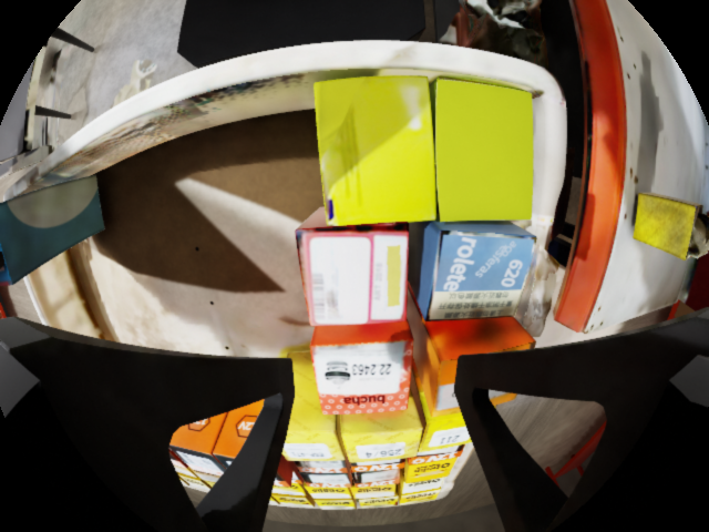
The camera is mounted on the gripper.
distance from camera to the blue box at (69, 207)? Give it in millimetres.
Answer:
About 132 mm.
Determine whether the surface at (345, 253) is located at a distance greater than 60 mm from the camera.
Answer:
Yes
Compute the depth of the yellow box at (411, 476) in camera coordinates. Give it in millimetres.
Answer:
About 227 mm.
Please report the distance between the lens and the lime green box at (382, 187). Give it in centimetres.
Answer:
It's roughly 11.9 cm from the lens.
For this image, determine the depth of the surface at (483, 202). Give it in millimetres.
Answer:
120 mm or so.
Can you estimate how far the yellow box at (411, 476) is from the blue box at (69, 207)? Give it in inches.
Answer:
That's roughly 17.5 in.
